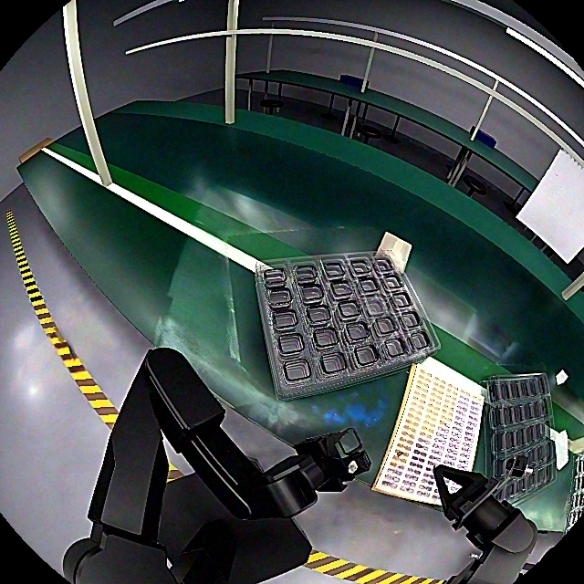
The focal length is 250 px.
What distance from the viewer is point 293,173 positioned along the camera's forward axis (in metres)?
0.98

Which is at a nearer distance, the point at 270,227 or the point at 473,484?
the point at 473,484

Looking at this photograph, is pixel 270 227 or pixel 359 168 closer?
pixel 270 227

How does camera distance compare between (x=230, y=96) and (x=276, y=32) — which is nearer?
(x=276, y=32)

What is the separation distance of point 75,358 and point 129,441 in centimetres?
154.8

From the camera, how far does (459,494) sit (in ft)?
0.68

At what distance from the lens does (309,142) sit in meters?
1.20

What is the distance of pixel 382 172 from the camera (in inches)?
43.44

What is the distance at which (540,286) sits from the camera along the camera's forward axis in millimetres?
820

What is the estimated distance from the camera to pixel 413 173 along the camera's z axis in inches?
45.82

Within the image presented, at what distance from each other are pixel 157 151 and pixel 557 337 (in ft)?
7.00

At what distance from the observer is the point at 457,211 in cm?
101.7

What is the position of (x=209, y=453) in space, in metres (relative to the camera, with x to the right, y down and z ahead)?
(-0.123, 0.242, 0.309)

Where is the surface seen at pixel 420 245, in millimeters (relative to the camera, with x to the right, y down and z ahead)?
(459, -165, 813)

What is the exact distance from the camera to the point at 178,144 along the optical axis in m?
1.10

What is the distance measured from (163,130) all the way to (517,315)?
2.09m

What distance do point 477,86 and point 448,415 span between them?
1.12 m
